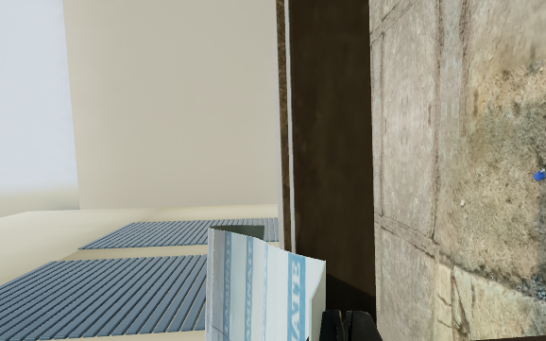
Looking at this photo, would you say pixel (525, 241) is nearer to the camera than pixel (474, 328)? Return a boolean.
True
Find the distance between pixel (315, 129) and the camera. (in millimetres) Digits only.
148
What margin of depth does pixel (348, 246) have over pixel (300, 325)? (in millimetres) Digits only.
27
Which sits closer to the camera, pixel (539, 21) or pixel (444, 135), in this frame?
pixel (539, 21)
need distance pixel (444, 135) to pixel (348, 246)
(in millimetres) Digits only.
1377
